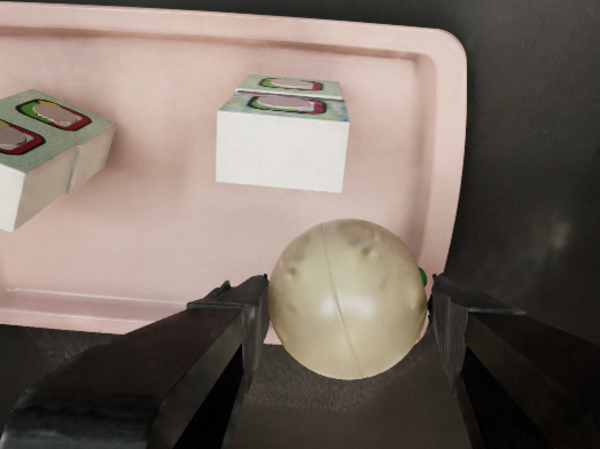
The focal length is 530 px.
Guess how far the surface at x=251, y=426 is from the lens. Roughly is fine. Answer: 29 centimetres
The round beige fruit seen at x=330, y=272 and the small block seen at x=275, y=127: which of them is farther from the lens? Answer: the small block
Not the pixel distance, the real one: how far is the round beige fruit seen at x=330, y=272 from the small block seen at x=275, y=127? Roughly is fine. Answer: 5 centimetres
